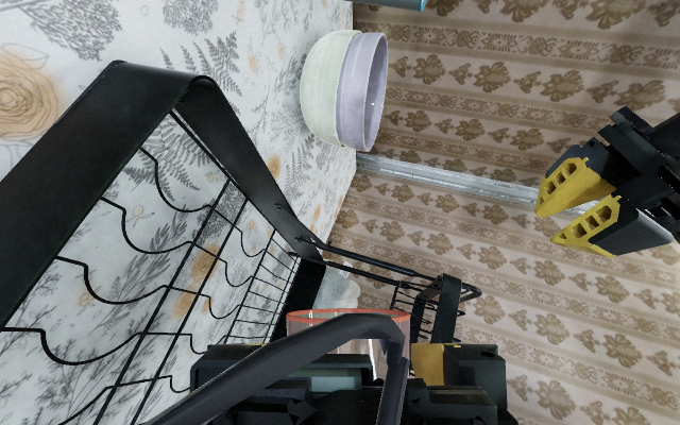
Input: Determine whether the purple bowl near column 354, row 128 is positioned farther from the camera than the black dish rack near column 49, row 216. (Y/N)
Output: Y
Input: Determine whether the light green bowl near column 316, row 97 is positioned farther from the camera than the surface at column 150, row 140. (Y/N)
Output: Y
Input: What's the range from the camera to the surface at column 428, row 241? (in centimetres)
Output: I'd say 76.7 cm.
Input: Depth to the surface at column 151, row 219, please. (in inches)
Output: I'd say 8.4 in.
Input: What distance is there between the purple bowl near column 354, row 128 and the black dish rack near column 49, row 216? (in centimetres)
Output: 29.9 cm
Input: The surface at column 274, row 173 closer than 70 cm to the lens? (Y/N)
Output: Y
